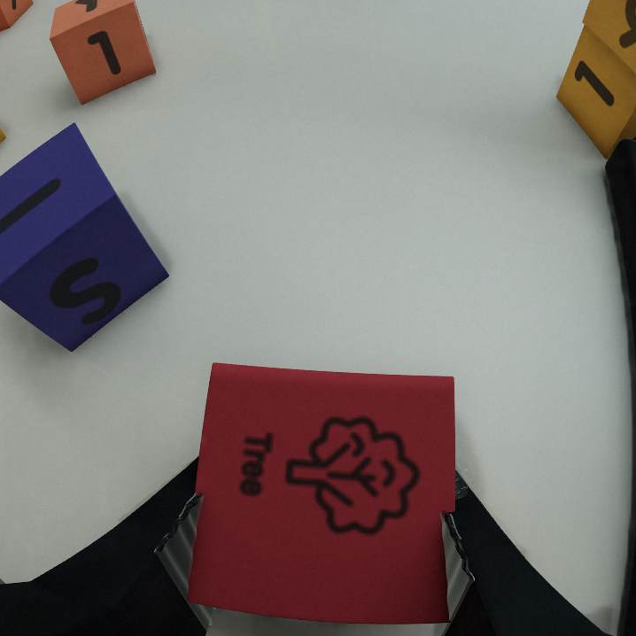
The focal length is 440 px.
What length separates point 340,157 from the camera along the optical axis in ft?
0.592

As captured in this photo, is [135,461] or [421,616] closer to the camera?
[421,616]

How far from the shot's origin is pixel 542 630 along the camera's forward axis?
0.046 m

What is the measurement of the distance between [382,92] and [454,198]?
7.5 centimetres

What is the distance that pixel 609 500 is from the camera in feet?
0.379

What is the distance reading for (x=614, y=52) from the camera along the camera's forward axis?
5.46 inches

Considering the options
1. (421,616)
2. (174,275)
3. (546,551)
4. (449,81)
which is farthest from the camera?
(449,81)

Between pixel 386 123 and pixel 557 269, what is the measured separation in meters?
0.101

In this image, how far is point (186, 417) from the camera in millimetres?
140

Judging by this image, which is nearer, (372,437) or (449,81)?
(372,437)

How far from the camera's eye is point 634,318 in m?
0.133

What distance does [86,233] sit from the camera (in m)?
0.119

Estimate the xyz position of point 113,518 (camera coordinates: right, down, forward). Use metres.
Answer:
(-0.069, 0.067, 0.127)

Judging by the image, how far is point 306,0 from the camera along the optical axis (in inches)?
9.69

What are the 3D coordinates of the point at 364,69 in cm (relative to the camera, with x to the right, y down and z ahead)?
(2.2, -13.1, 20.7)

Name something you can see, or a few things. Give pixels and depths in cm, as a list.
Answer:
- orange letter block (110, 62): 20.0 cm
- red letter block (367, 502): 7.6 cm

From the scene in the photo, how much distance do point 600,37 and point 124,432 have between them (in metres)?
0.255

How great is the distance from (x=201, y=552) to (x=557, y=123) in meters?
0.230
